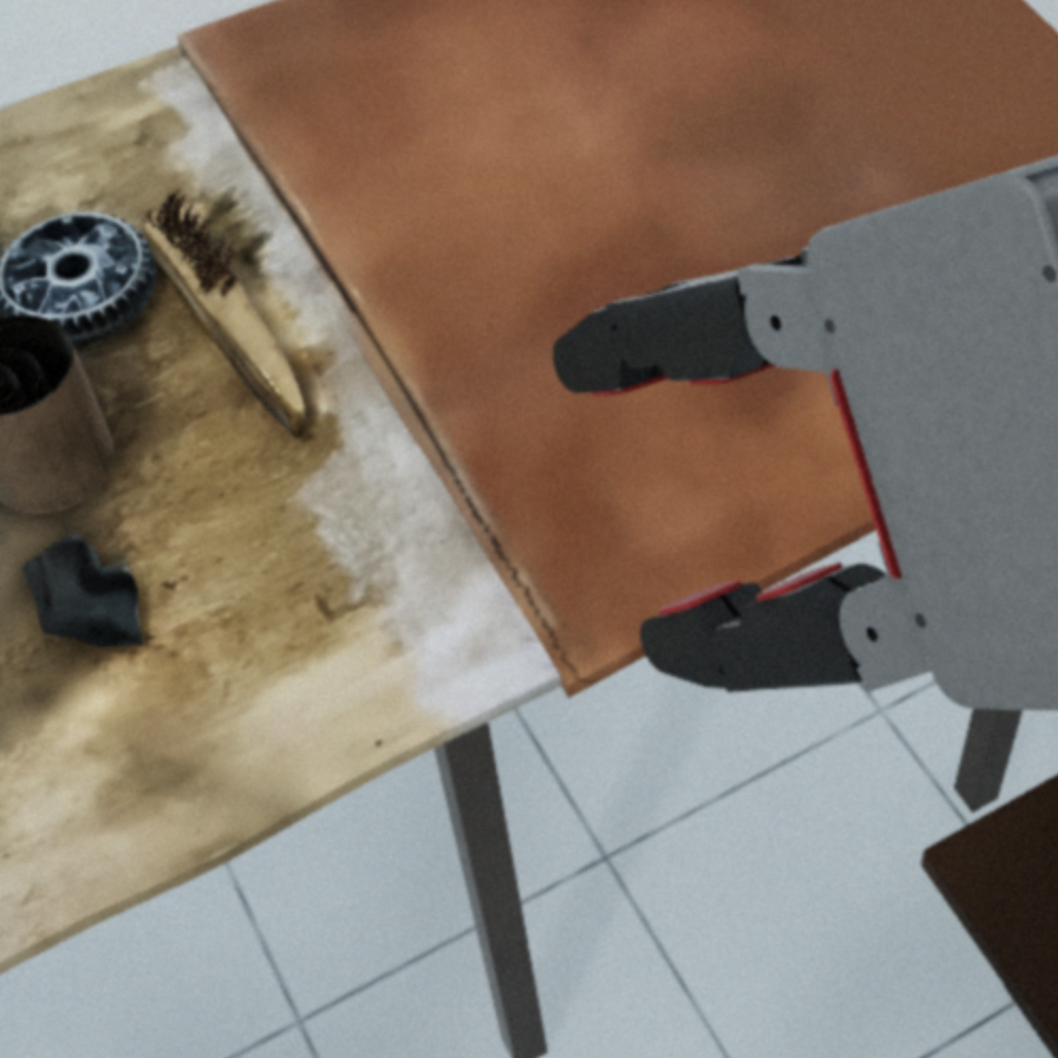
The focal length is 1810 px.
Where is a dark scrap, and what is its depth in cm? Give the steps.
Location: (62, 607)
Edge pixels: (38, 610), (135, 580)
Apparent size = sqrt((135 - 38)^2 + (610 - 580)^2) = 102 px
True size: about 5.7 cm
Distance = focal length * true size / apparent size = 1810 * 5.7 / 102 = 101.1 cm
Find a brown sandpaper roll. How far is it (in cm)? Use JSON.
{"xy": [43, 408], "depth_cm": 104.3}
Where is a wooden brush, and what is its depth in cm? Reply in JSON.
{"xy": [232, 310], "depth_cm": 117.9}
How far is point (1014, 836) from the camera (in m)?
1.47
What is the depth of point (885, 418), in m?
0.63
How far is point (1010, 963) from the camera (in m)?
1.40
